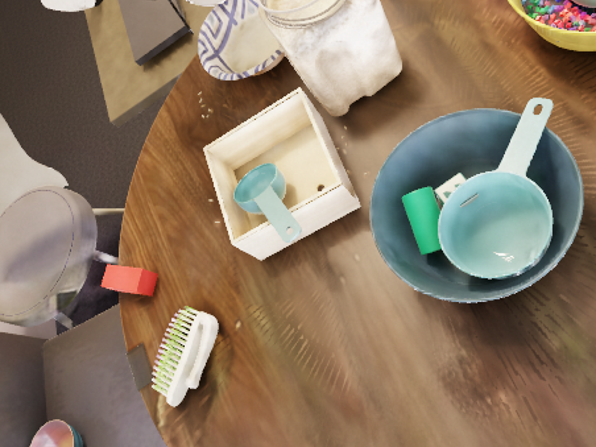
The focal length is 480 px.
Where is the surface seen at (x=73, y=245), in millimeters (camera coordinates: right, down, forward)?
(-748, 78, 1634)

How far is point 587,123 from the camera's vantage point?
441 millimetres

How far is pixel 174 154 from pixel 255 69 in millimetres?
162

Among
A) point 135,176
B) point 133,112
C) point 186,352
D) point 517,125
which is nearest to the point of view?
point 517,125

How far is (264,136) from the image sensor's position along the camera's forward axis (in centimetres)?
56.6

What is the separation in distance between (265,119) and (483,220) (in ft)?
0.850

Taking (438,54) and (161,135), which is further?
(161,135)

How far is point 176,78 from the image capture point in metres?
1.104

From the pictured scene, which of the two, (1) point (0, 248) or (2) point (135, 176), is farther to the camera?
(1) point (0, 248)

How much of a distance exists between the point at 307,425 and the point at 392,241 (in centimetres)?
20.0

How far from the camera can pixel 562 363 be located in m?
0.384

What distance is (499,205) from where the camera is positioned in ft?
1.425

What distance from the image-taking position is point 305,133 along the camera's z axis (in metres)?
0.572

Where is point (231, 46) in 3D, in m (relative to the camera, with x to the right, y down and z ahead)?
(-0.090, -0.241, 0.678)

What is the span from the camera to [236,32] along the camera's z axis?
680 millimetres

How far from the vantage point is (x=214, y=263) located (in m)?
0.574

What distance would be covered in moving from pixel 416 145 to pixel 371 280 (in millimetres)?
140
